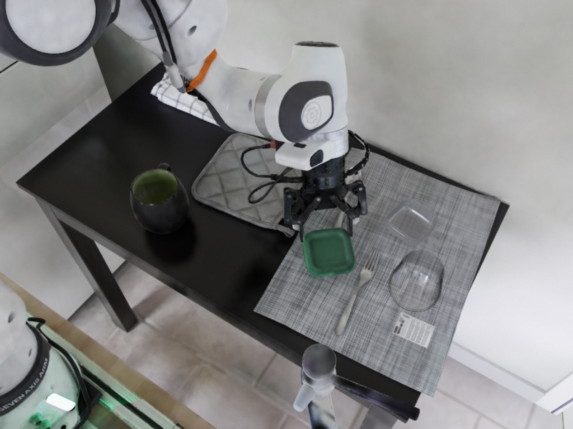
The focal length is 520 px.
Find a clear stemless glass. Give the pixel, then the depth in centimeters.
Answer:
(413, 273), 95.1 centimeters

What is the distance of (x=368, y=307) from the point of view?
3.069 feet

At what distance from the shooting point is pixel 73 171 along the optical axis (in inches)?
44.13

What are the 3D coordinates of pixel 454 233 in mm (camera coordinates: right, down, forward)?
(331, 37, 1030)

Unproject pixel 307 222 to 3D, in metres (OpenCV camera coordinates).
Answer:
(0.042, 0.016, 1.043)

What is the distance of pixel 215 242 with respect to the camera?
1016mm

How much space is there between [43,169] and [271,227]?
0.52 m

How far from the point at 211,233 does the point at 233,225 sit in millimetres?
46

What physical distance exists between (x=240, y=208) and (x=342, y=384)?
70.8 cm

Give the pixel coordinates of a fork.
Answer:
[366, 275]

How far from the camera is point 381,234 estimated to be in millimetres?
1027

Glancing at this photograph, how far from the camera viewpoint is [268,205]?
105.4 centimetres

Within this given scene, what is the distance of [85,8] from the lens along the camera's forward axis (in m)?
0.41

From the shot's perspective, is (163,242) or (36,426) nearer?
(36,426)

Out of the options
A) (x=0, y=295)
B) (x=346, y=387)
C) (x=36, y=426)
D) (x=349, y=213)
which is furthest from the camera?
(x=349, y=213)

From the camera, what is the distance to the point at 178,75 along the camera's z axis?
55.3cm

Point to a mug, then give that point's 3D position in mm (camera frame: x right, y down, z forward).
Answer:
(156,215), at (-236, 2, 949)

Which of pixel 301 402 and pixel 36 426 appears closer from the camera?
pixel 301 402

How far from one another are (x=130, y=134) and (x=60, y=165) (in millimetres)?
163

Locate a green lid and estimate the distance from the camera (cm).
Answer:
(334,257), 93.3 cm

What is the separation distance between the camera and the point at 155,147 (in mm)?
1161
